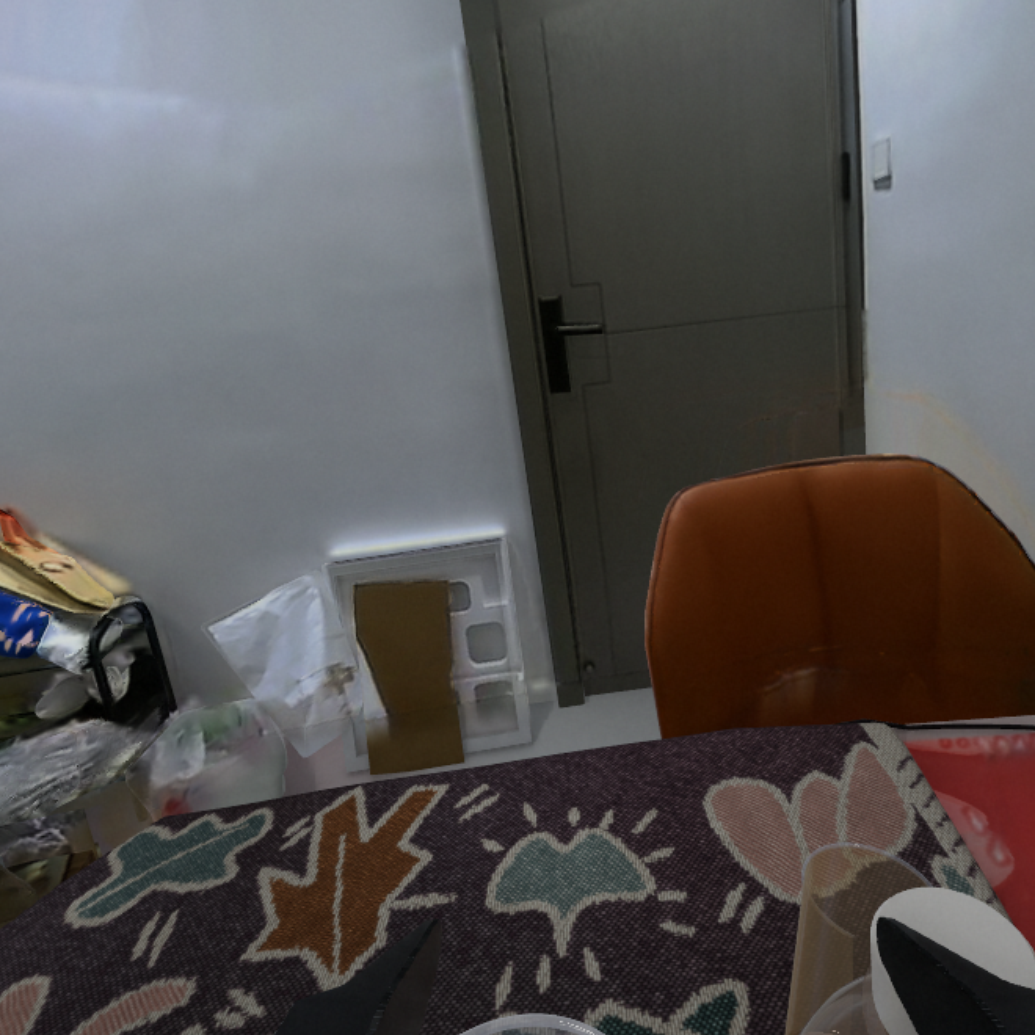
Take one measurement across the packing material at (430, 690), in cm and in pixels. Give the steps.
Actual size ≈ 51.6 cm
Edges: (412, 550), (441, 766)
Size in pixels = sqrt((441 - 412)^2 + (766 - 550)^2) = 218 px
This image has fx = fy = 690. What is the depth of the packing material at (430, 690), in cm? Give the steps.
Distance = focal length * actual size / size in pixels = 690 * 51.6 / 218 = 163.3 cm
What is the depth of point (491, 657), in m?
1.70
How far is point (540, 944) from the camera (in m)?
0.40
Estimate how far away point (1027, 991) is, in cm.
9.8
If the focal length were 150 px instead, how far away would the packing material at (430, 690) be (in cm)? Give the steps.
Distance = focal length * actual size / size in pixels = 150 * 51.6 / 218 = 35.5 cm
